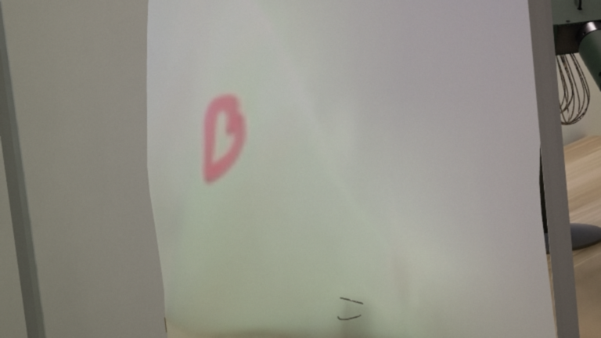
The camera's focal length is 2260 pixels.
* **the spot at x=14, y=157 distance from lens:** 2.5 m
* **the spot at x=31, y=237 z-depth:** 2.6 m
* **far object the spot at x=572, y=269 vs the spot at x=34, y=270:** the spot at x=34, y=270
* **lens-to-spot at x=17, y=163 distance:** 2.5 m
